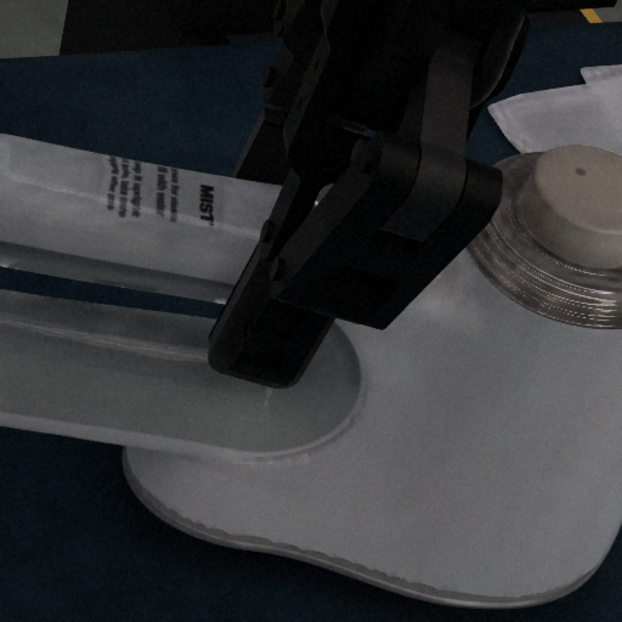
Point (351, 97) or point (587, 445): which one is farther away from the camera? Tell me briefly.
Farther: point (587, 445)
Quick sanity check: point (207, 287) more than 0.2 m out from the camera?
Yes.
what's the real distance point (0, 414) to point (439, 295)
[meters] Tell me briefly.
Close to 0.107 m.
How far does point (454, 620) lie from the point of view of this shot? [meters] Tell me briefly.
0.532 m.
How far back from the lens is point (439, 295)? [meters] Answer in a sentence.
It's 0.470 m away.
